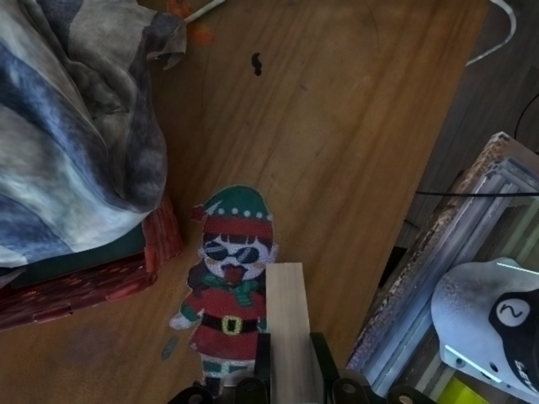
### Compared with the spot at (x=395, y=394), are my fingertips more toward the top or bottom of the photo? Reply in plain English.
The fingertips are closer to the top edge than the spot at (x=395, y=394).

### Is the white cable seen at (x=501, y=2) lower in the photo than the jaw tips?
No.

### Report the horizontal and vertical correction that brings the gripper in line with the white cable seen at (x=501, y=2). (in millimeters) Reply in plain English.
The planar move that aligns the end effector with the white cable seen at (x=501, y=2) is 195 millimetres to the right and 256 millimetres up.

